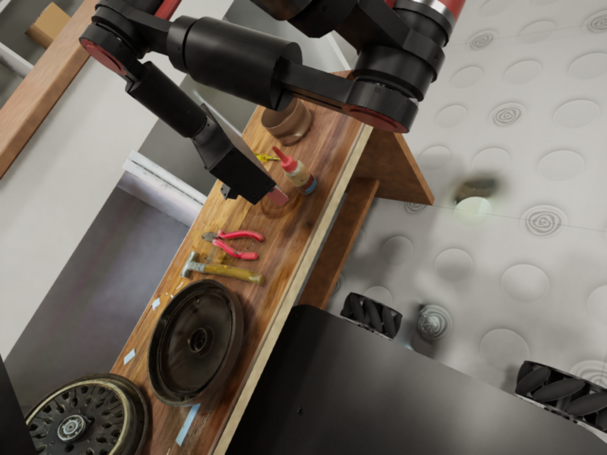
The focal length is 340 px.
Camera distance of the spot at pixel x=98, y=333? [inches] Number only.
=> 42.6
What's the distance to the spot at pixel x=601, y=41 from the camera position? [inches] Number only.
=> 38.0
quick check: the red handled pliers located at x=210, y=238 or the long light-blue strip located at x=179, y=436 closer to cam?
=> long light-blue strip
